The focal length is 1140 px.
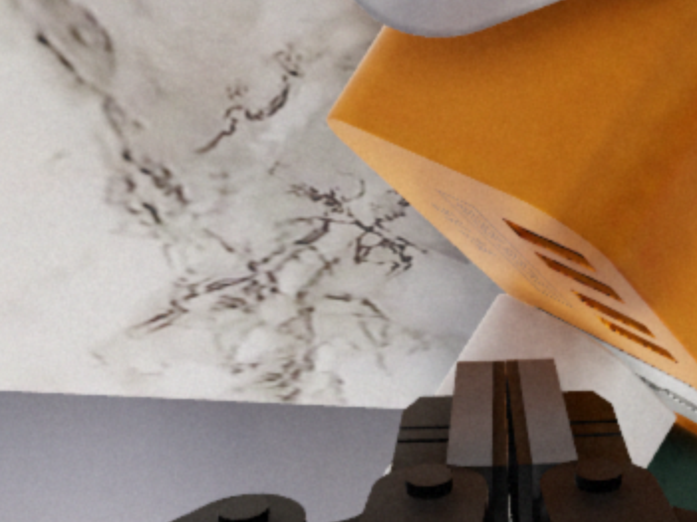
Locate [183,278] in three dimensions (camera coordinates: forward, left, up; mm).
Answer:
(248, 35, -4)

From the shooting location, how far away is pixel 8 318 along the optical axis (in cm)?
26.6

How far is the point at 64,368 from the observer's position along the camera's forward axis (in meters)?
0.290

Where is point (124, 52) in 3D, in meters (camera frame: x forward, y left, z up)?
(0.183, 0.035, 0.033)

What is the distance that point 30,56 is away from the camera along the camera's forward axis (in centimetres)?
18.4

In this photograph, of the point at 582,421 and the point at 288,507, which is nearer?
the point at 288,507

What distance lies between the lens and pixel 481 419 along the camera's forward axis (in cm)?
13.4

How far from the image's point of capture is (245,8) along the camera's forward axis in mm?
173

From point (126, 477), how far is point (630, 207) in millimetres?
273

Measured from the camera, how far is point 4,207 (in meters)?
0.224

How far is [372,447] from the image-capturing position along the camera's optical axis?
0.380 metres

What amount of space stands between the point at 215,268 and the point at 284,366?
0.169ft

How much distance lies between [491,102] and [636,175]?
20 millimetres

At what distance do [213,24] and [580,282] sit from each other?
0.229ft

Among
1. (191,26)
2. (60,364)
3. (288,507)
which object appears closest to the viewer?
(288,507)

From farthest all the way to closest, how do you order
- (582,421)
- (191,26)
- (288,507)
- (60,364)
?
(60,364) > (191,26) > (582,421) > (288,507)

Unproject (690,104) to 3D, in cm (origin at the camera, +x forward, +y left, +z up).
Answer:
(12.5, -3.9, 1.8)

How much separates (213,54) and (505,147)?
0.225 ft

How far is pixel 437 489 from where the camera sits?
11.3cm

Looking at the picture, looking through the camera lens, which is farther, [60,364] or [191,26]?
[60,364]

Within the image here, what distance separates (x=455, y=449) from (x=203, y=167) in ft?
0.326

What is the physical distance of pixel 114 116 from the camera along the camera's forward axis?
0.648ft
